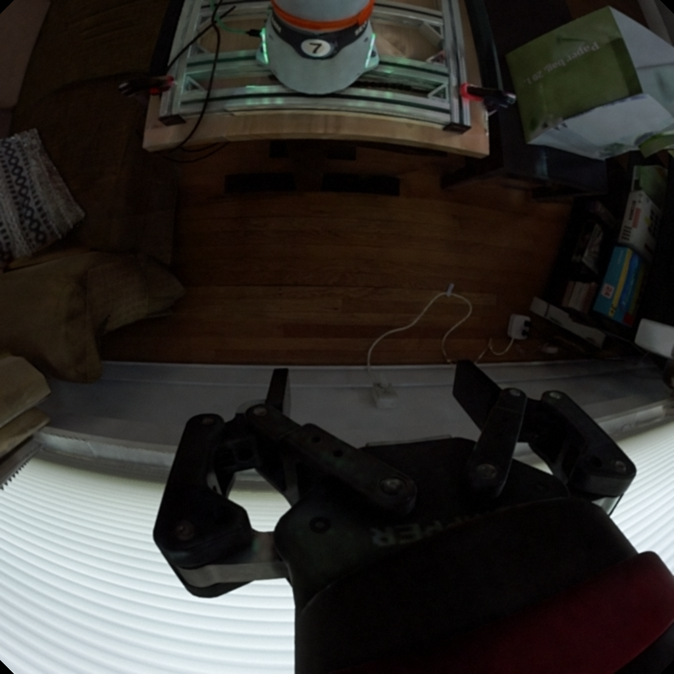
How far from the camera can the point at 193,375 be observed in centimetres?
117.3

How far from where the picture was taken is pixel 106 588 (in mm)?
244

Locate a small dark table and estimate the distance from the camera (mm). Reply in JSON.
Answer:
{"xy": [509, 150], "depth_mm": 702}

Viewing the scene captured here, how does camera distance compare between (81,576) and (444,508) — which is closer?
(444,508)

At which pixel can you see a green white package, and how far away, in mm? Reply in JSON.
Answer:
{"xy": [599, 109], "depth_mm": 411}

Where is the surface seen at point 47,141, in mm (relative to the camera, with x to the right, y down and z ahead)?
(-861, -583, 548)

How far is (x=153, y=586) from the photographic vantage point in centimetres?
26.8

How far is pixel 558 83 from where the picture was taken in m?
0.479

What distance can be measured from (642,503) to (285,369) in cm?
69.3

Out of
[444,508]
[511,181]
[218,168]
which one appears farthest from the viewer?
[511,181]

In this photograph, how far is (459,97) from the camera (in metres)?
0.412

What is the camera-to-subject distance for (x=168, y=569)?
30.1 centimetres

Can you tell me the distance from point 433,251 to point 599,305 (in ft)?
2.356

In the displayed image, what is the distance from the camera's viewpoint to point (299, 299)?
1.231m

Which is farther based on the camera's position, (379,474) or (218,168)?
(218,168)

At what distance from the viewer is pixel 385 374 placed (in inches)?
49.80

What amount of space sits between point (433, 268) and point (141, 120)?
114.7 cm

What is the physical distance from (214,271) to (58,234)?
63.6 centimetres

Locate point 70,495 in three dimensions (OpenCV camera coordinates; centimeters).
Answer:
(-46.5, 27.8, 37.7)

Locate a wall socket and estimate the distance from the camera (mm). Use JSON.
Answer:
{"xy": [390, 399], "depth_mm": 1007}
